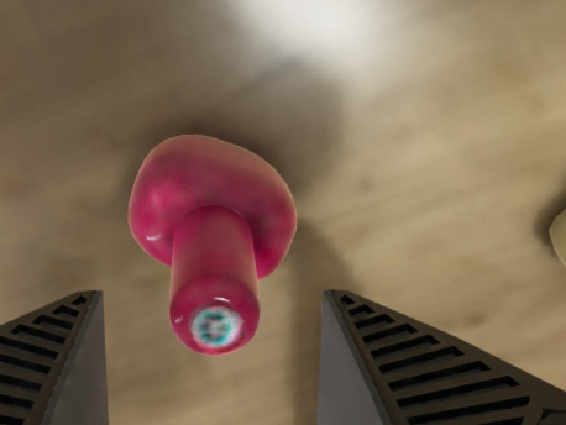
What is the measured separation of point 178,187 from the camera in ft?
0.533

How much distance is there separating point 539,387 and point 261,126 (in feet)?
0.374

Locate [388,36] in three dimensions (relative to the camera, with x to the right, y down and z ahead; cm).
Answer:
(2.6, -4.4, 19.0)

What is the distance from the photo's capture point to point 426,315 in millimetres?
224

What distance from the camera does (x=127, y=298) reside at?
0.212m

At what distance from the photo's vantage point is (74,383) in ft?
0.331

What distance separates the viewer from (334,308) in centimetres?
12.3

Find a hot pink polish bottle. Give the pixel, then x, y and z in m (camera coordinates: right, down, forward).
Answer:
(260,187), at (-0.005, -0.006, 0.170)

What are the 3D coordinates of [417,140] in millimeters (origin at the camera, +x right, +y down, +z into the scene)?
(36, -19, 202)

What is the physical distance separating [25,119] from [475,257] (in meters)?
0.132

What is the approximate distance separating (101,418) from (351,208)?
104mm

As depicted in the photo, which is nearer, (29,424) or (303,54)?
(29,424)

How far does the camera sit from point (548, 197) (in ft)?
0.696

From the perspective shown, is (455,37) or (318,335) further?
(318,335)

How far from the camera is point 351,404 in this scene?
107mm

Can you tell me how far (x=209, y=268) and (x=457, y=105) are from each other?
96 millimetres

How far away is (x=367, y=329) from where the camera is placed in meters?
0.115

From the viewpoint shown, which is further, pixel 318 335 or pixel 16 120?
pixel 318 335
